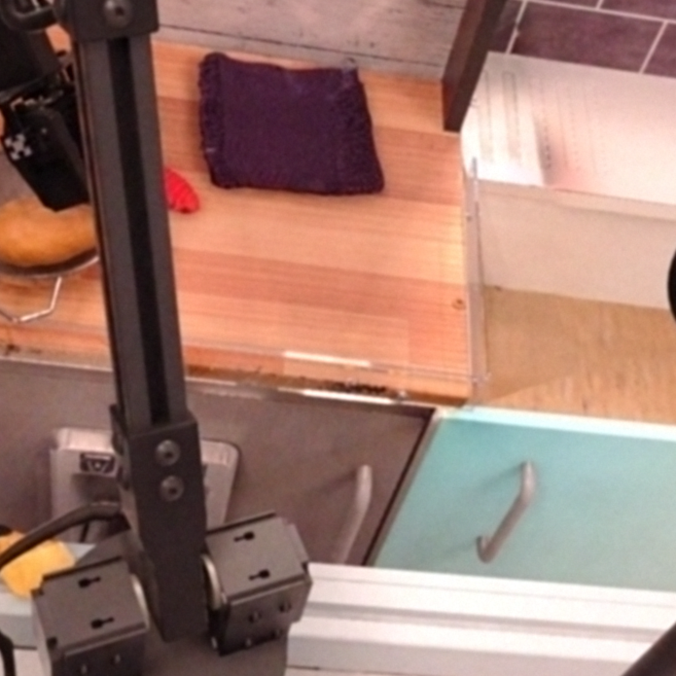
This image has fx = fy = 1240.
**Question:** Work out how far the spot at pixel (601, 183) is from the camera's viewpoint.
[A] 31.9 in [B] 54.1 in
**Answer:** A

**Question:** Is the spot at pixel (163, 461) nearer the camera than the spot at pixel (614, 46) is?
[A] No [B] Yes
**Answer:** B

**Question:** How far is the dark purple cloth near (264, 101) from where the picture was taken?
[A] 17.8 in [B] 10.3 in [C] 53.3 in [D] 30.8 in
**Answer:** D

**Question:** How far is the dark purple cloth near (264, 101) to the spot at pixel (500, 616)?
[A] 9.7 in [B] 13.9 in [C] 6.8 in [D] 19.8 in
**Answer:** B

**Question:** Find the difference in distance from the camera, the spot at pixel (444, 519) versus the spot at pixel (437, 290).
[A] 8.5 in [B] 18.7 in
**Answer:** A

